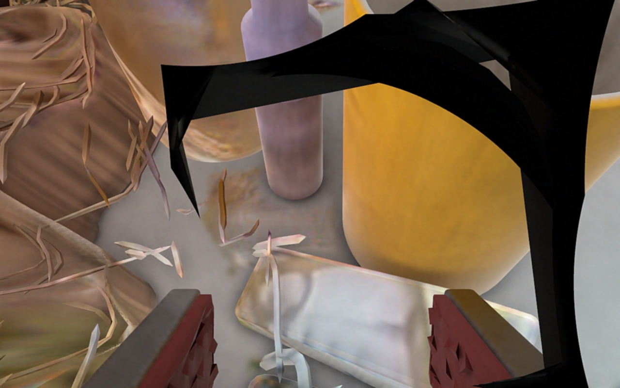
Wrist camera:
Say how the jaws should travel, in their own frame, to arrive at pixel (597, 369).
It's 10.5 centimeters to the right, 5.2 centimeters down and 8.7 centimeters forward.
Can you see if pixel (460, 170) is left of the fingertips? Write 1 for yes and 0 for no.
0
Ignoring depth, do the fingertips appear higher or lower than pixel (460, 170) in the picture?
The fingertips are lower in the picture.
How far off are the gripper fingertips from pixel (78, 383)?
I'd put it at 9.3 centimeters.
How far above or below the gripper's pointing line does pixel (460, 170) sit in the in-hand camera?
It's 2.7 centimeters up.
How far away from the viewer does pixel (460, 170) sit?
11.2 centimeters, roughly.
